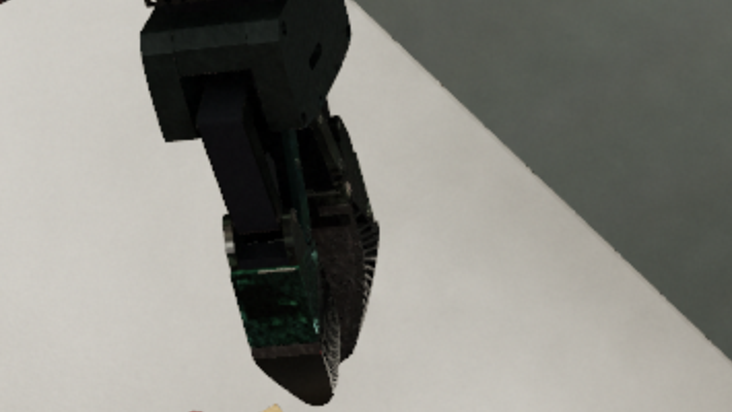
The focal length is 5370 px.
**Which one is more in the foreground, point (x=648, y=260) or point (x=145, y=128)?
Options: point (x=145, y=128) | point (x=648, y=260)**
point (x=145, y=128)

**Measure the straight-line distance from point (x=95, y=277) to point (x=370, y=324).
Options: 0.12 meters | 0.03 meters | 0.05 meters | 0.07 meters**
0.12 meters

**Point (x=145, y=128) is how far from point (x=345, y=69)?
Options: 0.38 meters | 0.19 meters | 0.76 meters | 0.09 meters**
0.09 meters

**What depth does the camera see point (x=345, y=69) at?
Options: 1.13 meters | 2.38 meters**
2.38 meters

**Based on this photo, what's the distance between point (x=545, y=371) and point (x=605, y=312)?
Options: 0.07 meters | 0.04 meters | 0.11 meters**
0.04 meters

